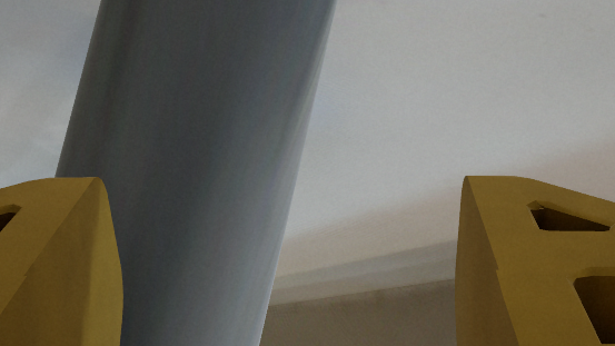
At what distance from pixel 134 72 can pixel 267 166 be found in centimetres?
1.6

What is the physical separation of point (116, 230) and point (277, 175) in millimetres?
18

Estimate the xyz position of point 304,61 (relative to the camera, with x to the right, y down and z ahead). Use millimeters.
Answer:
(0, -12, 108)

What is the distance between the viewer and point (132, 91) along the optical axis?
0.336 feet

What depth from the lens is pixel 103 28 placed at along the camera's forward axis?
0.107m

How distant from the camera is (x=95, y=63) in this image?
0.107m

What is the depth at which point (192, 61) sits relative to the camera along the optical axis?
0.102 m

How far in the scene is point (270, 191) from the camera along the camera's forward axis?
10.6 centimetres

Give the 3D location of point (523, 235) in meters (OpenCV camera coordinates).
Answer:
(0.014, 0.004, 0.066)

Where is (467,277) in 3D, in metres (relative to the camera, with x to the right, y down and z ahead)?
(0.012, 0.008, 0.078)

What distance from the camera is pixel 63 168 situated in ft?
0.349

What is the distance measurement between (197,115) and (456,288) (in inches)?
1.24

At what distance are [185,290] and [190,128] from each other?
0.016 metres

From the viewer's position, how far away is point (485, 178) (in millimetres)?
78

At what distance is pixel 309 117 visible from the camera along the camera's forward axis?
0.369ft

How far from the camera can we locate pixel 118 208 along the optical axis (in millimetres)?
100

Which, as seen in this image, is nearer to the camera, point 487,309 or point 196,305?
point 487,309

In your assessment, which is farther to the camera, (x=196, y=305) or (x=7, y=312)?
(x=196, y=305)

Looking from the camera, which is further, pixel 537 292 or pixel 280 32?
pixel 280 32

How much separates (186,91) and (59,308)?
0.037 meters
